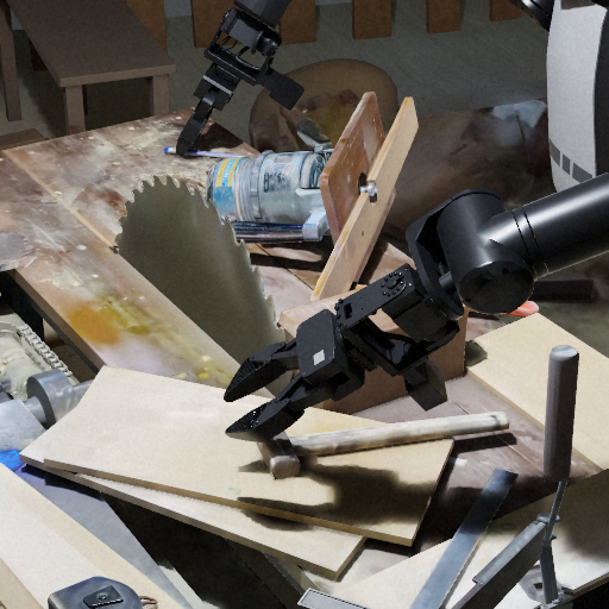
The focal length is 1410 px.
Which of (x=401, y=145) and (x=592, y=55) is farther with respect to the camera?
(x=401, y=145)

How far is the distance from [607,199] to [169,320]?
30.67 inches

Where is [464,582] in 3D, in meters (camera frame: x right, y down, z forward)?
(0.171, 0.296, 1.499)

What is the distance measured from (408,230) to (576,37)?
0.528 metres

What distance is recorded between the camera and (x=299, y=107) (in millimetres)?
4132

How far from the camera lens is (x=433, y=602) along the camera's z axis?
57.54 inches

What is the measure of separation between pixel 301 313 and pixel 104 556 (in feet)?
1.402

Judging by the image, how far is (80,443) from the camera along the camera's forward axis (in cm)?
167.1

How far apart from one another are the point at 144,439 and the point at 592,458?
1.769 ft

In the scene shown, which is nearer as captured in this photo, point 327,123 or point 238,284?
point 238,284

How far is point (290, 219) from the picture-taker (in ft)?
6.868

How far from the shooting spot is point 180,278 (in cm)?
197.3

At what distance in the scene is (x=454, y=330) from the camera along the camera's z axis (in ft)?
4.800

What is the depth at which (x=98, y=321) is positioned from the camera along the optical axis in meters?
1.965

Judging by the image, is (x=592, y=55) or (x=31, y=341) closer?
(x=592, y=55)

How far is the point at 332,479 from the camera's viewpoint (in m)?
1.625

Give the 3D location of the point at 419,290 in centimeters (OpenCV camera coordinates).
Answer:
(11.6, -1.4, 142.4)
